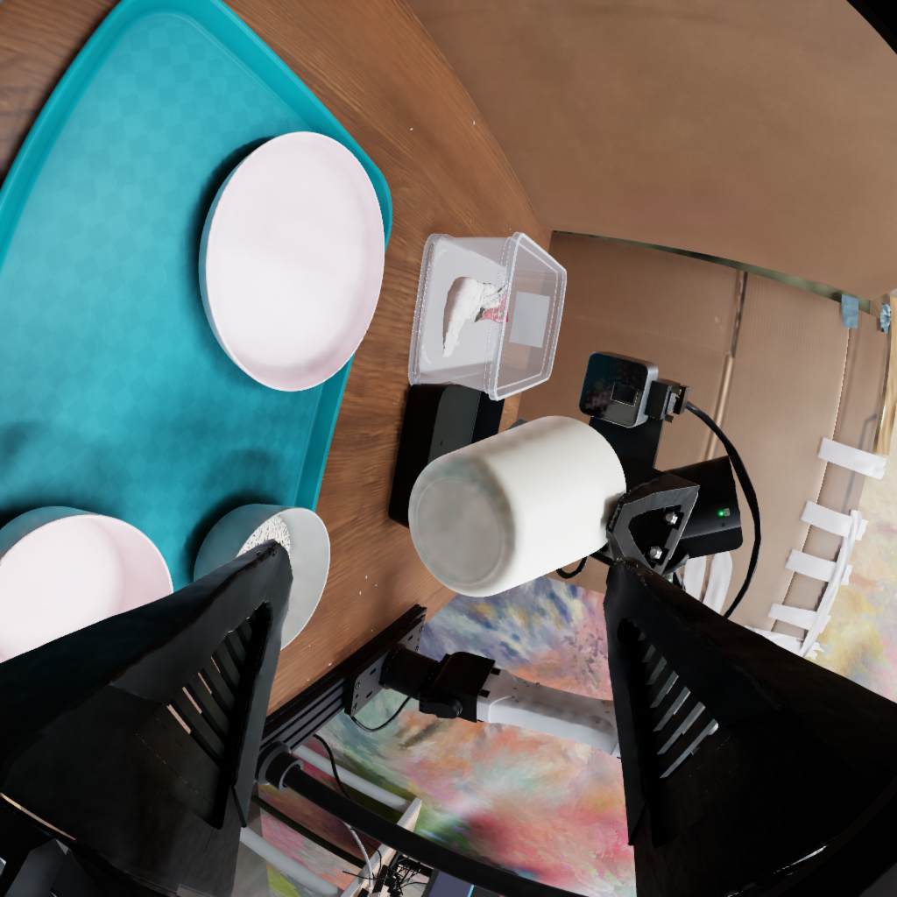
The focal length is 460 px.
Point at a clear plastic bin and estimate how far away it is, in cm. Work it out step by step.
Position in the image: (480, 363)
Edge pixels: (483, 391), (505, 237)
Apparent span = √((505 − 483)² + (391 − 237)²) = 156 px
Real span ≈ 16.7 cm
Distance = focal length × real span ÷ apparent span = 460 × 16.7 ÷ 156 = 49.2 cm
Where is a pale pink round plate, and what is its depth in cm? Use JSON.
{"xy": [291, 217], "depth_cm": 28.5}
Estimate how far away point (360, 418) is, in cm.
45.6
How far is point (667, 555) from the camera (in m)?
0.234
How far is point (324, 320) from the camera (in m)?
0.353
